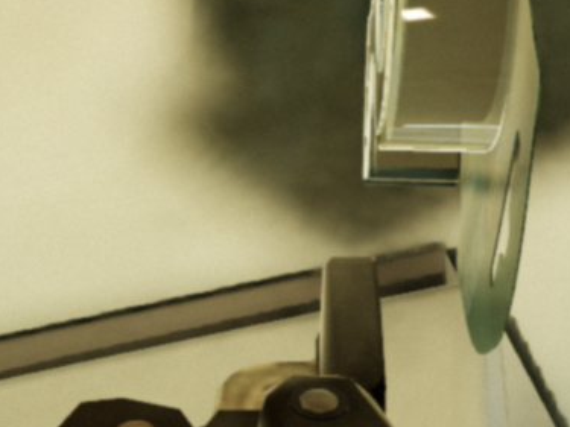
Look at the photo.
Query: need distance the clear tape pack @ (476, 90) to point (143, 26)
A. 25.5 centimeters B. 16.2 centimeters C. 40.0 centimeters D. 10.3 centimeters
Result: D. 10.3 centimeters
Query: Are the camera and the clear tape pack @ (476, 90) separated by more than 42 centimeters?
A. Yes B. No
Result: B. No
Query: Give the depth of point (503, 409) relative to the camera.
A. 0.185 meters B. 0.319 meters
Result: B. 0.319 meters
